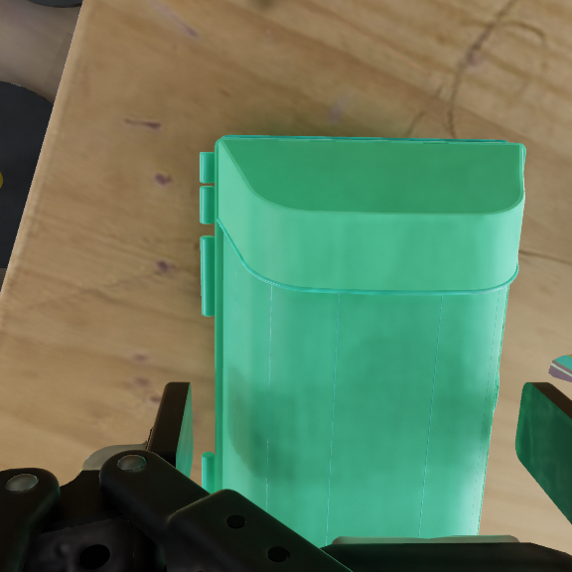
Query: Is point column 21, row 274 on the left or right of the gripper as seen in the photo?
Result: From what I can see, left.
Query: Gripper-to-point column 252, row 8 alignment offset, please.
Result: 2.6 cm to the left and 11.2 cm up.
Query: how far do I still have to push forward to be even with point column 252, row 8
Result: 6.4 cm ahead.
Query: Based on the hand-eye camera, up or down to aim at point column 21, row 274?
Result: Up, in its own frame.
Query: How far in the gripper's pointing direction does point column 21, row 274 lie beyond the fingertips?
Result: Close to 6.4 cm.
